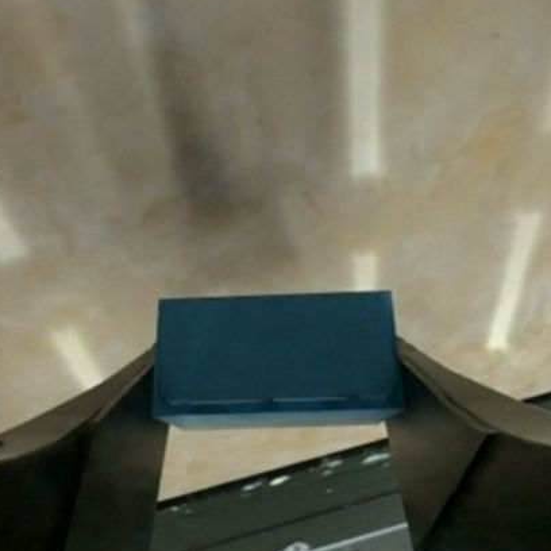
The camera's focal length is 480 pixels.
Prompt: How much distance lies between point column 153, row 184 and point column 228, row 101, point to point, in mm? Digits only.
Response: 35

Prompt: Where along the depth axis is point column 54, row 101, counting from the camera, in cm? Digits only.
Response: 13.4

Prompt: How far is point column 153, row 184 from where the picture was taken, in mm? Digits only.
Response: 154

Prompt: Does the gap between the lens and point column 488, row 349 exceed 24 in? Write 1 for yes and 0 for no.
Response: 0

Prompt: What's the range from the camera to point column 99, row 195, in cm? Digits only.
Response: 15.2

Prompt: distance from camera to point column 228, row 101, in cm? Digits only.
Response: 14.5

